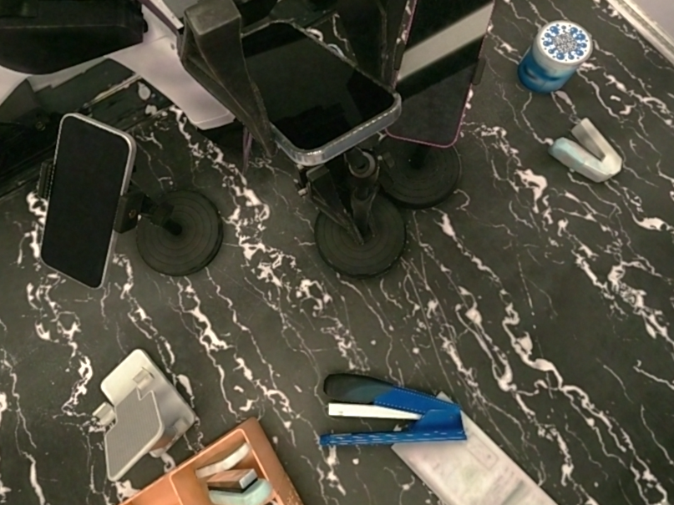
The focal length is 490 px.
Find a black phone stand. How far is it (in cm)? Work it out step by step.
Location: (179, 243)
Edge pixels: (160, 272), (176, 190)
Size in pixels = sqrt((176 - 160)^2 + (272 - 190)^2) = 84 px
Actual size ≈ 10.7 cm
Depth = focal length * actual size / size in pixels = 490 * 10.7 / 84 = 62.4 cm
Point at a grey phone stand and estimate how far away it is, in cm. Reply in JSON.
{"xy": [135, 397], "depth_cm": 51.3}
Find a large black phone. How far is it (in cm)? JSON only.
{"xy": [320, 87], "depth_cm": 31.3}
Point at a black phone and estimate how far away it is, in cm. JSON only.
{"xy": [93, 146], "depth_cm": 40.2}
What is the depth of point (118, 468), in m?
0.444
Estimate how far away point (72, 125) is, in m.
0.405
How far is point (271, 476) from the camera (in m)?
0.475
